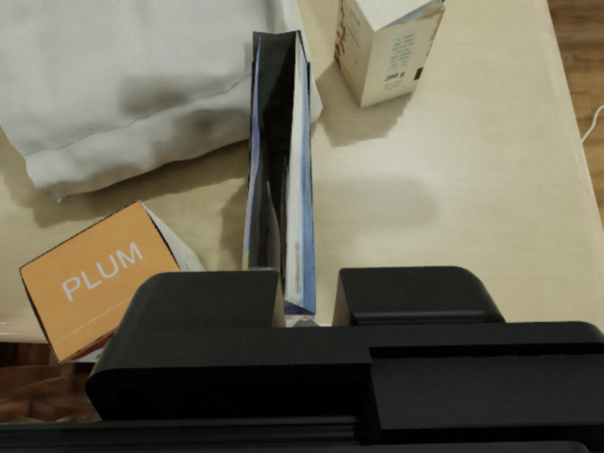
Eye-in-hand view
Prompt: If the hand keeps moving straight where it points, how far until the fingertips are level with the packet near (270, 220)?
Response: Around 12.3 centimetres.

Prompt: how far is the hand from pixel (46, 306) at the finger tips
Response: Around 17.1 centimetres.

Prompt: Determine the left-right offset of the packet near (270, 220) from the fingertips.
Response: Left: 2.3 centimetres.

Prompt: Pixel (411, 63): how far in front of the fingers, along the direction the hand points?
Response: Around 30.4 centimetres.

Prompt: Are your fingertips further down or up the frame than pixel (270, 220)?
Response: Down.

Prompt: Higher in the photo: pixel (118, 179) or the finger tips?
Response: Pixel (118, 179).

